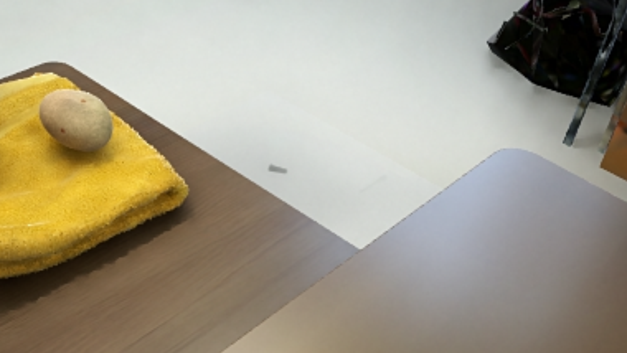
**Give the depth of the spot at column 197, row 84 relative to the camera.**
2072 mm

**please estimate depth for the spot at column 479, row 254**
397 mm

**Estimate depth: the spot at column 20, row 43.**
2112 mm

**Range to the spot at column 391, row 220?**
1762 mm

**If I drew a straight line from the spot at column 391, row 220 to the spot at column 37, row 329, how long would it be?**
1311 mm

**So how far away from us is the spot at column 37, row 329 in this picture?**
490 mm

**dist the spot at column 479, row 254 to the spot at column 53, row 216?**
271 mm

